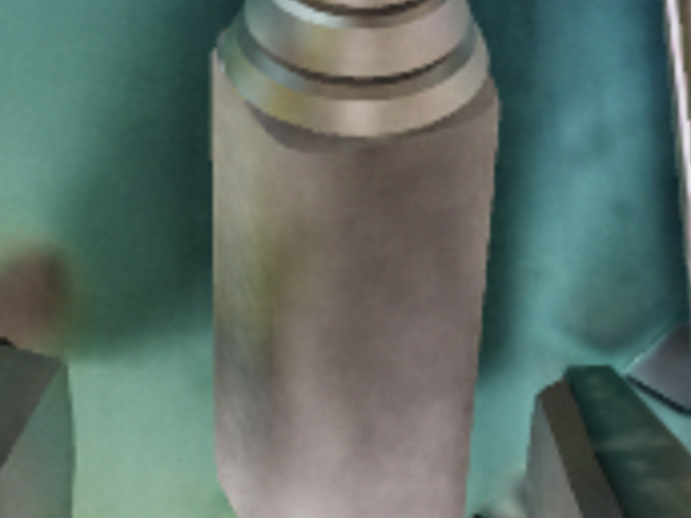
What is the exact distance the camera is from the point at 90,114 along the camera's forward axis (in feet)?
0.47

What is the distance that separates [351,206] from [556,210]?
23 millimetres

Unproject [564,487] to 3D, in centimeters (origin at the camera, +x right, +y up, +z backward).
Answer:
(1.1, -1.1, -12.3)

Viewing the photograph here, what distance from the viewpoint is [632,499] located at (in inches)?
4.64

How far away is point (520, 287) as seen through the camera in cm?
15.2

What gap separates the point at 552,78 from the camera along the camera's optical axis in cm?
14.3

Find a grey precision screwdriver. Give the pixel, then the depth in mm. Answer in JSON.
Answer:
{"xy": [403, 94], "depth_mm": 127}

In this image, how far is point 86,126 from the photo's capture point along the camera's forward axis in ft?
0.48

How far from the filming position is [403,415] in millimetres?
141

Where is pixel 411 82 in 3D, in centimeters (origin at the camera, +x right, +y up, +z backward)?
(0.3, 0.9, -12.7)

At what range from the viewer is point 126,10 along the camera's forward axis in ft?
0.46

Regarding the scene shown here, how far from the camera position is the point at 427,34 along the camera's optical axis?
0.13m
